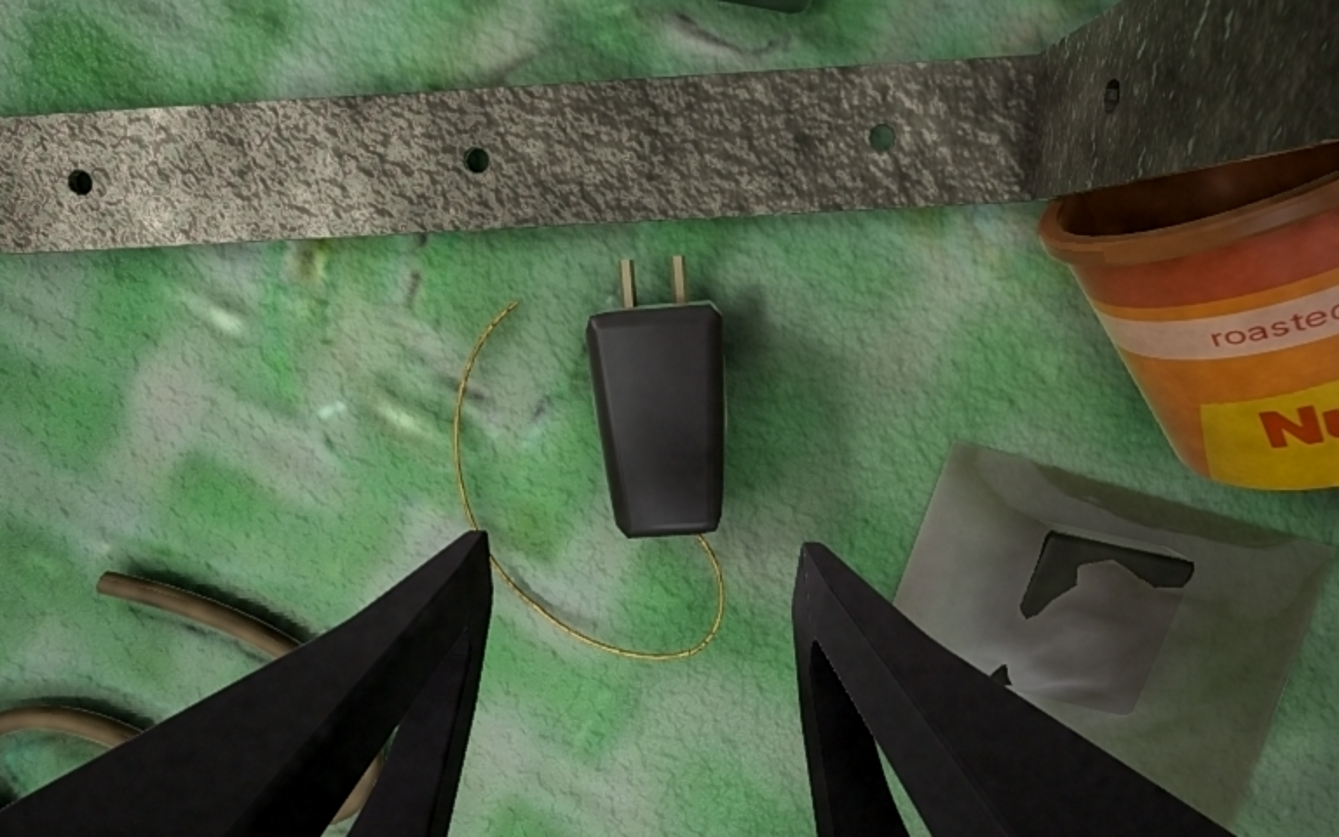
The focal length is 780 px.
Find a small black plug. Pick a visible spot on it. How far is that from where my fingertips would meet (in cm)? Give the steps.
Where the fingertips would meet: at (644, 567), depth ≈ 12.0 cm
Small black plug: at (679, 435), depth ≈ 14.3 cm
Ahead = object depth − fingertip depth = 14.3 − 12.0 = 2.3 cm
Right of the fingertips ≈ 0.6 cm
Down from the fingertips ≈ -2.0 cm
Total distance = √(ahead² + right² + down²) = √(2.3² + 0.6² + (-2.0)²) = 3.1 cm
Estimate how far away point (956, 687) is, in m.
0.074
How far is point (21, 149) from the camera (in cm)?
15.9
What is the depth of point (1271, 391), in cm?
11.8
